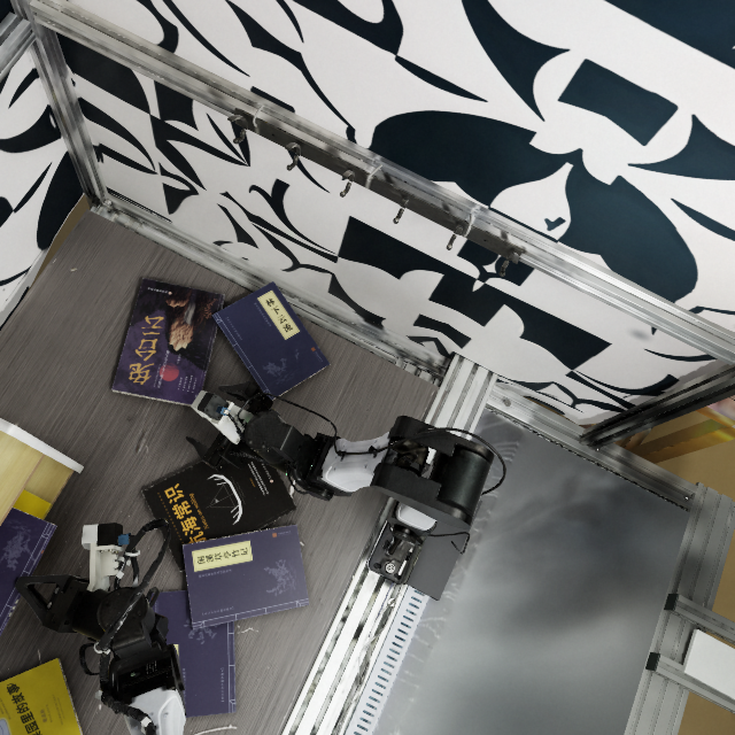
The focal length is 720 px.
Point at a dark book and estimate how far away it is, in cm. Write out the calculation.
Pixel: (167, 374)
Edges: (154, 399), (182, 286)
Span in pixels = √((182 - 154)² + (399 - 286)²) = 116 px
True span ≈ 20.9 cm
Distance from the camera = focal length × true span / span in pixels = 720 × 20.9 / 116 = 129.7 cm
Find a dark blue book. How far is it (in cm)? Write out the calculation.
Pixel: (271, 562)
Edges: (187, 587), (302, 566)
Span in pixels = √((302 - 187)² + (587 - 566)²) = 117 px
True span ≈ 18.3 cm
Distance from the camera = focal length × true span / span in pixels = 720 × 18.3 / 117 = 112.6 cm
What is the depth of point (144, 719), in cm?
81.3
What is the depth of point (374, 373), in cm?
130.1
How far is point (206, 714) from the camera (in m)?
1.09
